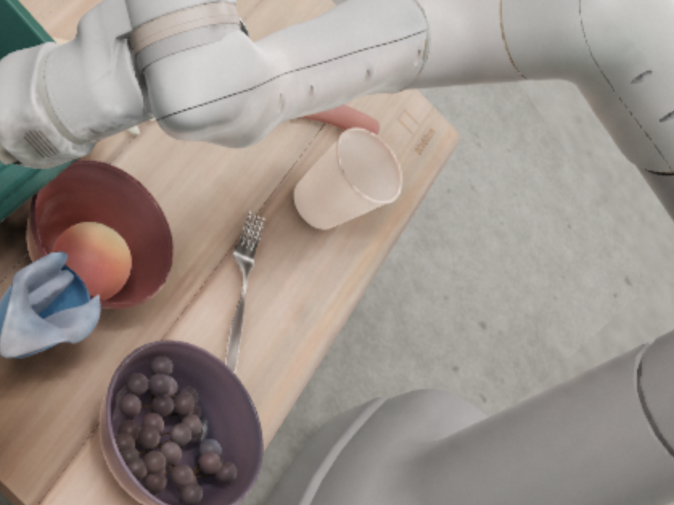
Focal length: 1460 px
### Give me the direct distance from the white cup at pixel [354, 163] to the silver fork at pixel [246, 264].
Between the white cup at pixel [354, 163] and the silver fork at pixel [246, 264], the distance is 0.18 m.

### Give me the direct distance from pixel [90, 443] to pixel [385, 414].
Between pixel [90, 443] and pixel [385, 414], the distance is 0.70 m.

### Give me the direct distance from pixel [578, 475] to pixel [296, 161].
Between pixel [578, 475] and pixel [296, 161], the distance is 0.45 m.

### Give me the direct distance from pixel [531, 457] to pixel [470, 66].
Between pixel [531, 457] and pixel [470, 66], the distance is 0.50 m.

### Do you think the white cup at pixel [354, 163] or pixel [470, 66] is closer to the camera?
The nearer to the camera, of the white cup at pixel [354, 163] and pixel [470, 66], is pixel [470, 66].

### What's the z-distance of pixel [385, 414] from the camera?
The distance between the lens and pixel [385, 414] is 1.93 m.

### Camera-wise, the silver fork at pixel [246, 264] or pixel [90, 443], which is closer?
In the comparison between the silver fork at pixel [246, 264] and pixel [90, 443], the closer to the camera is pixel [90, 443].

